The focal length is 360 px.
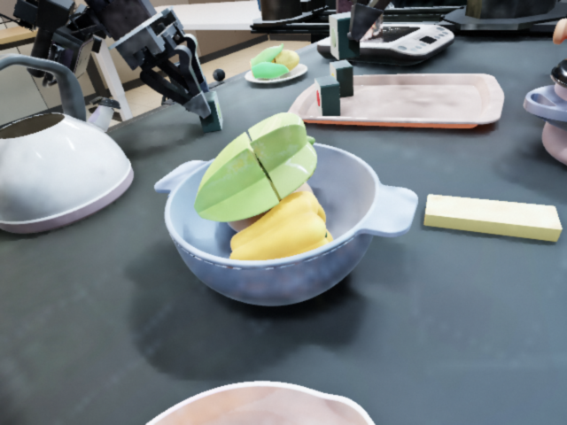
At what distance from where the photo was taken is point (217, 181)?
19.0 centimetres

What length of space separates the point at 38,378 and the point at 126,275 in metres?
0.073

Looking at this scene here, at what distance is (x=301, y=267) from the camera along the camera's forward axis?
0.160m

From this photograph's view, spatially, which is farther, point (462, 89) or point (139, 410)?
point (462, 89)

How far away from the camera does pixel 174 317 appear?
0.207 m

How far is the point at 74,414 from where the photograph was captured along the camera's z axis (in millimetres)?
167

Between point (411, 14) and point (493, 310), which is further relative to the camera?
point (411, 14)

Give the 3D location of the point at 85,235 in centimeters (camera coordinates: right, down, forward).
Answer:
(-15.6, 1.8, 28.6)

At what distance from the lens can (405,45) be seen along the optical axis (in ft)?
1.726

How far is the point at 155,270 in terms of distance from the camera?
0.242 metres

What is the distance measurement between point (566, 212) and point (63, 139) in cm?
37.3

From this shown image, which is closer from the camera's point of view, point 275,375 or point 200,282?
point 275,375

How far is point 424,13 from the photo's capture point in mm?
833

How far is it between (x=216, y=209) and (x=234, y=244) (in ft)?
0.071

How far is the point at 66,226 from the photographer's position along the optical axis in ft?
0.986

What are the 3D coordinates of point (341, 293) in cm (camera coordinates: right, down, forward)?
(3.3, 4.6, 20.6)

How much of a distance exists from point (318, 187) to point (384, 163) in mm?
95
